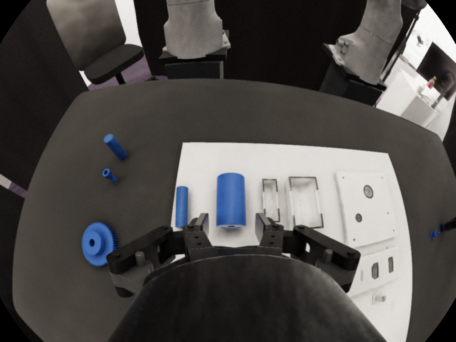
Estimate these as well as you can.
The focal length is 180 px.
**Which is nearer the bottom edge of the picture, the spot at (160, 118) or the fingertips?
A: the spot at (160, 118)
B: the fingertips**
B

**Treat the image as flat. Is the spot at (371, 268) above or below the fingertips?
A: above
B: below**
B

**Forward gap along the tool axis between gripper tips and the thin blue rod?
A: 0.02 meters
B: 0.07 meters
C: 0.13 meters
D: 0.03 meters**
D

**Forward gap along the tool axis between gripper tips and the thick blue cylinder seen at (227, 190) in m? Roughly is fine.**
0.03 meters

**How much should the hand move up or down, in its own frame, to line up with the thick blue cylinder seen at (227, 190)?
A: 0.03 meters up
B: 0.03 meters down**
A

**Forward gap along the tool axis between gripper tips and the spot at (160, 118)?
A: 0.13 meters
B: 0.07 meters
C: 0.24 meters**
A

